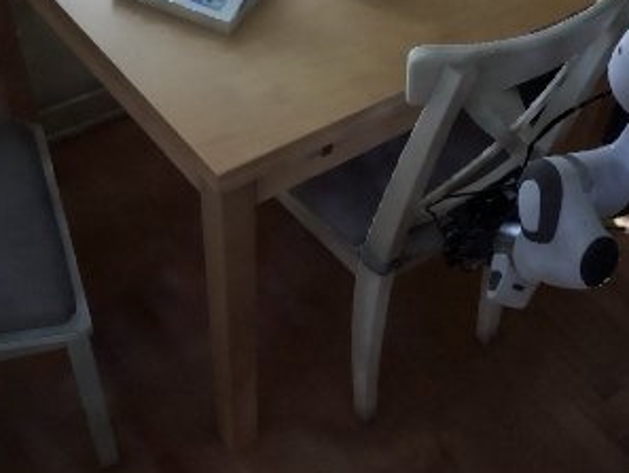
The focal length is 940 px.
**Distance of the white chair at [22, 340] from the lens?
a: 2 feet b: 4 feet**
b

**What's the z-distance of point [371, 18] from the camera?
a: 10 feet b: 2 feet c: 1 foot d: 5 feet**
d

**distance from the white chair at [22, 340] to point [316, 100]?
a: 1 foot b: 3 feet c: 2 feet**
c

